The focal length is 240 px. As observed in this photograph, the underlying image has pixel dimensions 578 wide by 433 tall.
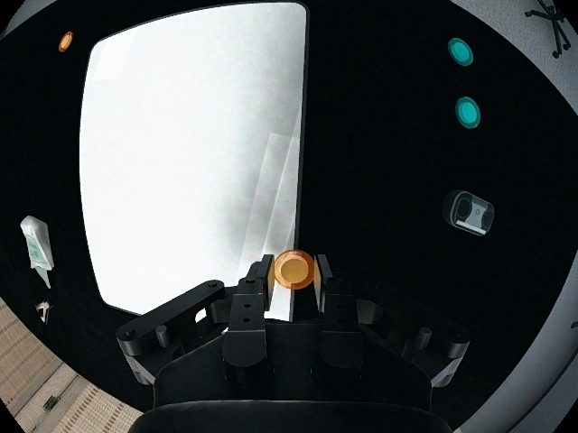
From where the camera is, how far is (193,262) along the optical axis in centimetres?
18.7

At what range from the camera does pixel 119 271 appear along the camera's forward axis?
194 millimetres

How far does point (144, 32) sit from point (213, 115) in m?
0.123

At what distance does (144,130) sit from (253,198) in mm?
112

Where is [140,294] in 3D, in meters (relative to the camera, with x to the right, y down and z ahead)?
(-0.153, 0.080, 0.199)

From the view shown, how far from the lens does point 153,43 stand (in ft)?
0.472

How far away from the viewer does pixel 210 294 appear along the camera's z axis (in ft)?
0.322

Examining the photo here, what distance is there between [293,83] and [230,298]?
0.147m

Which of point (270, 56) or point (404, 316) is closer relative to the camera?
point (404, 316)

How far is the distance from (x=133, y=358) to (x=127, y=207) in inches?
6.28

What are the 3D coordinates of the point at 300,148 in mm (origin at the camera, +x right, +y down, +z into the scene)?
(8, -49, 163)

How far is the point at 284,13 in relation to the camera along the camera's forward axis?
0.138 m

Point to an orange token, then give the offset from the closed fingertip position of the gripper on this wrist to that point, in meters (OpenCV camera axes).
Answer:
(290, 264), offset (-0.003, -0.005, 0.000)

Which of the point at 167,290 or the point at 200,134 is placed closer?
the point at 200,134

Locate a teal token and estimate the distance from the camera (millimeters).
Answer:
(463, 108), 147 millimeters

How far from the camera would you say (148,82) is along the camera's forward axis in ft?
0.501

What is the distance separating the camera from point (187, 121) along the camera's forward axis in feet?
0.527

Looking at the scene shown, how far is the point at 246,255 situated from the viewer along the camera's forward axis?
18.3cm

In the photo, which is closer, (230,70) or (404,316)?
(404,316)
